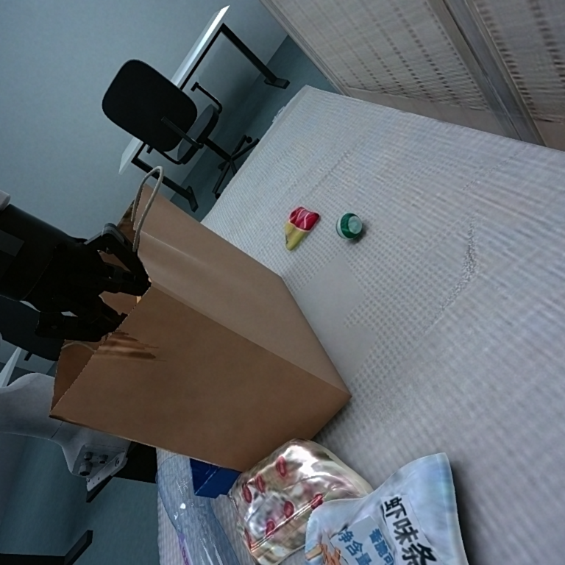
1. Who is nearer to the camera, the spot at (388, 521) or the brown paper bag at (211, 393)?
The spot at (388, 521).
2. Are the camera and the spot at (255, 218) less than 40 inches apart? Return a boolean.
True
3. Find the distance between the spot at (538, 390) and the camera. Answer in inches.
11.7 inches.
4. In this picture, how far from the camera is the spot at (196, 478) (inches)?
19.0 inches.
